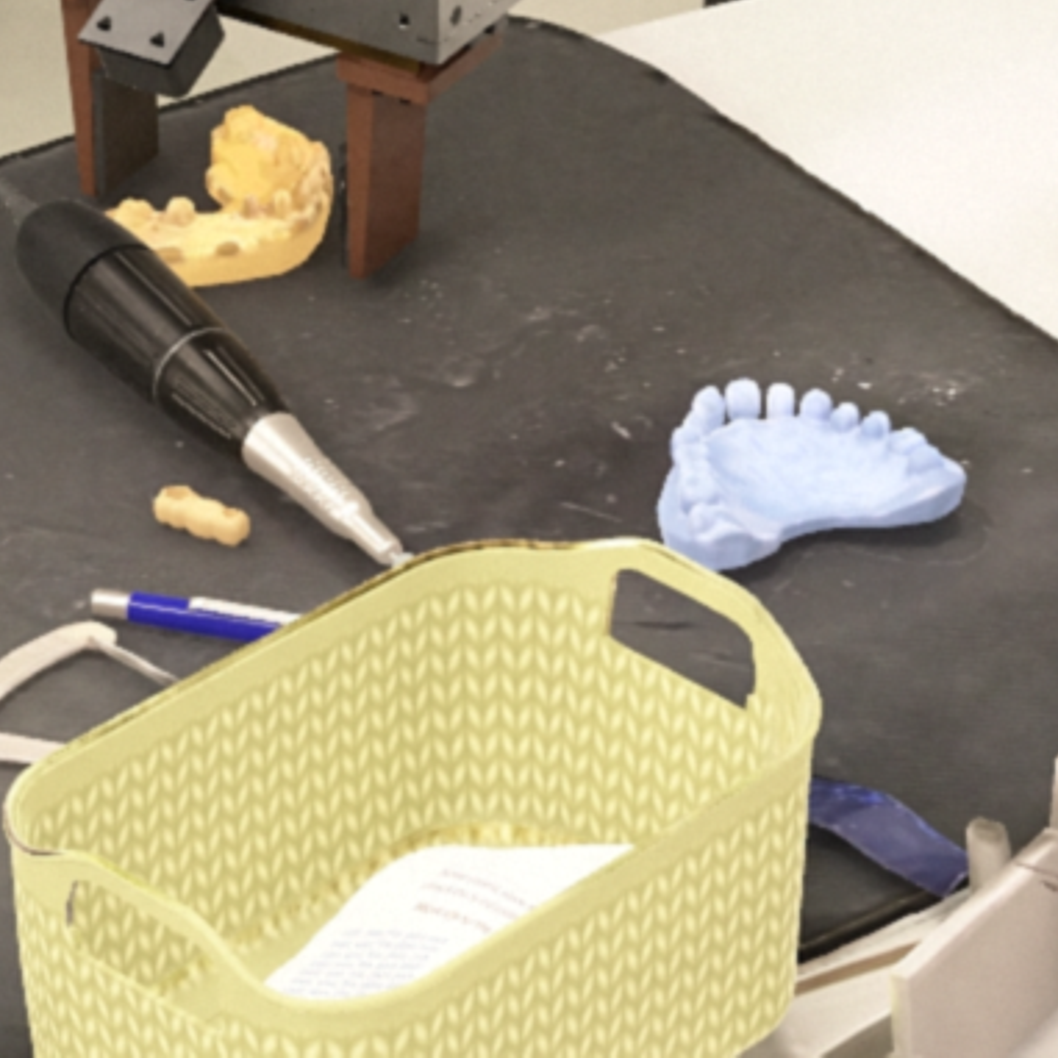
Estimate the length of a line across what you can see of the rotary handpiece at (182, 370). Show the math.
Physical size ≈ 2.7 cm
Edge pixels: (150, 403), (227, 326)
Size in pixels = √((227 − 150)² + (403 − 326)²) = 109 px
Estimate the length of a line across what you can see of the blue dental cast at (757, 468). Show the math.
Physical size ≈ 6.4 cm
Edge pixels: (663, 491), (915, 431)
Size in pixels = √((915 − 663)² + (491 − 431)²) = 259 px
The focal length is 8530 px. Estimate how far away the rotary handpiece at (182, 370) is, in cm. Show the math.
Distance = focal length × physical size / size in pixels = 8530 × 2.7 / 109 = 211.3 cm
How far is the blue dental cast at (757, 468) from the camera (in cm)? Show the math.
Distance = focal length × physical size / size in pixels = 8530 × 6.4 / 259 = 210.8 cm
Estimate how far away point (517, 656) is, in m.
1.93
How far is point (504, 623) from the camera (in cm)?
192.8
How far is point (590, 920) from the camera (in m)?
1.81
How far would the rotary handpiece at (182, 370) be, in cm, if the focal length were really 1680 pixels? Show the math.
Distance = focal length × physical size / size in pixels = 1680 × 2.7 / 109 = 41.6 cm
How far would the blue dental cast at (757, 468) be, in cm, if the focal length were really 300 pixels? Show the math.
Distance = focal length × physical size / size in pixels = 300 × 6.4 / 259 = 7.4 cm
